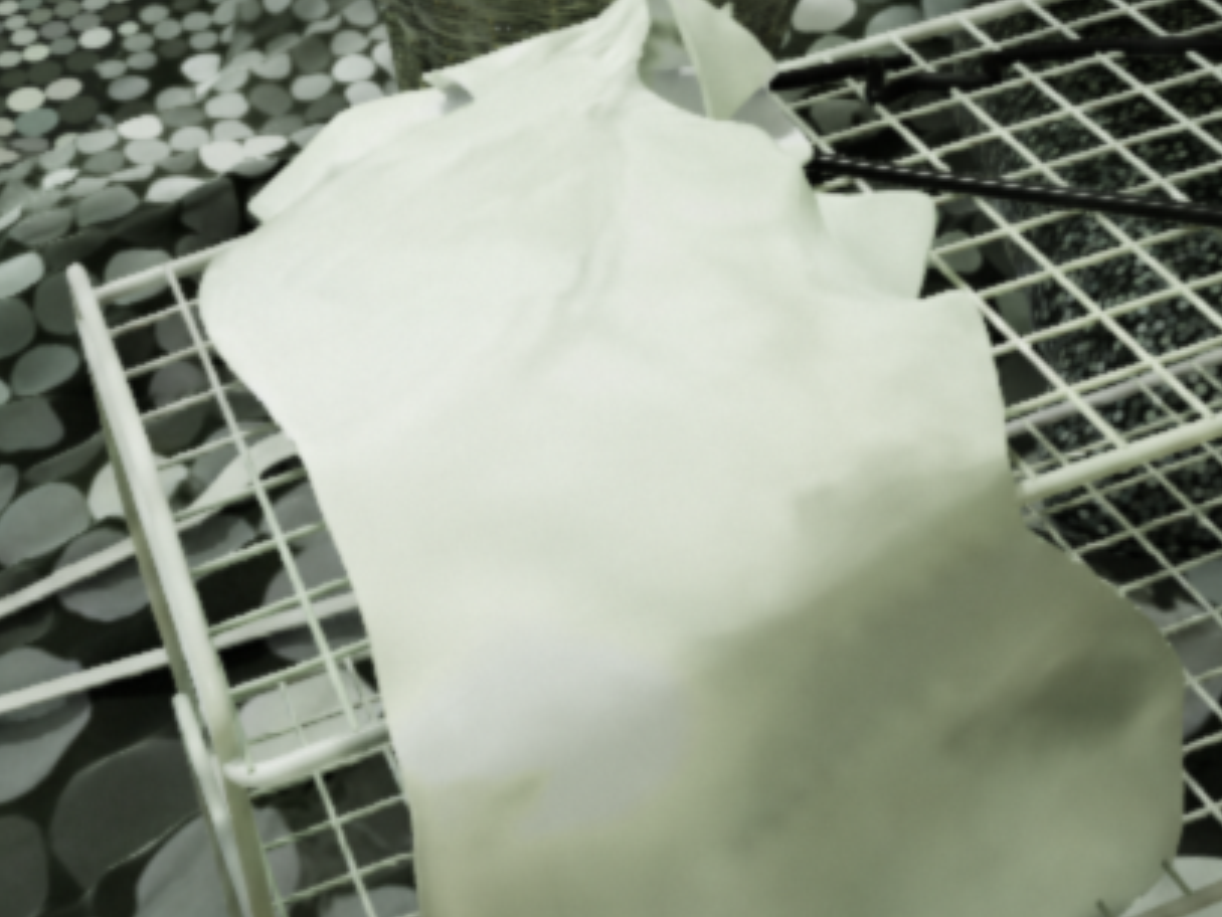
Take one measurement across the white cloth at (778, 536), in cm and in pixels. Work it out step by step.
Real size ~ 17.6 cm
Endpoints: (386, 719), (1004, 432)
Size in pixels = sqrt((1004 - 386)**2 + (719 - 432)**2) = 681 px
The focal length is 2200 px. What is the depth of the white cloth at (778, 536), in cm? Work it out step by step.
Distance = focal length * real size / size in pixels = 2200 * 17.6 / 681 = 56.9 cm
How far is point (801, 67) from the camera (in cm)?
78.3
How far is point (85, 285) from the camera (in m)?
0.692
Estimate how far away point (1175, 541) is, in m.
1.033
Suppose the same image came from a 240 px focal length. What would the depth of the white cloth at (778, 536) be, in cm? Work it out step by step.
Distance = focal length * real size / size in pixels = 240 * 17.6 / 681 = 6.2 cm
